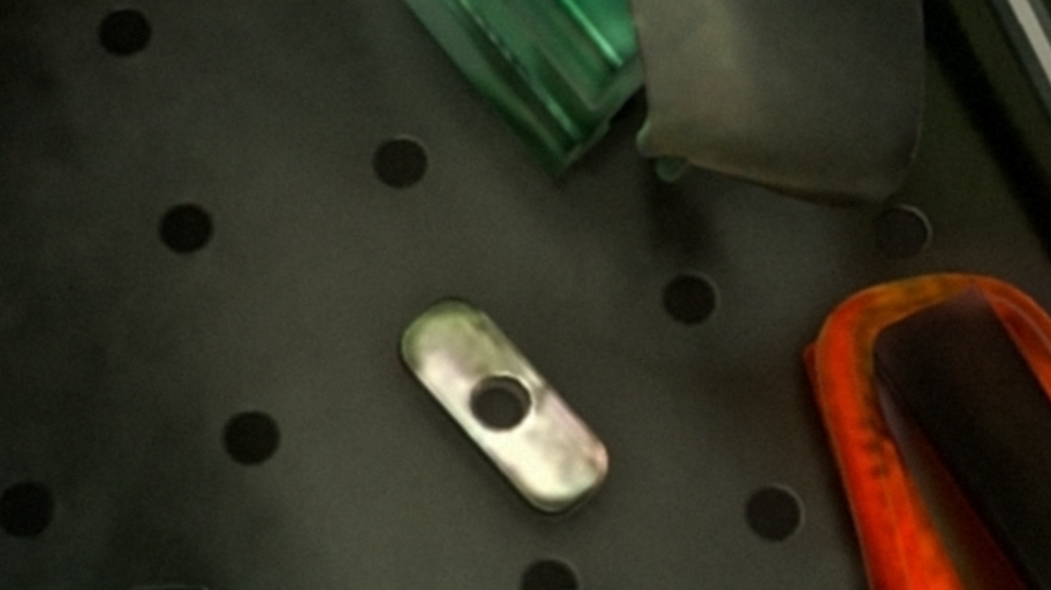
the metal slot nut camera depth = 21.1 centimetres
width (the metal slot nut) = 1.1 centimetres
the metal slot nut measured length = 2.7 centimetres
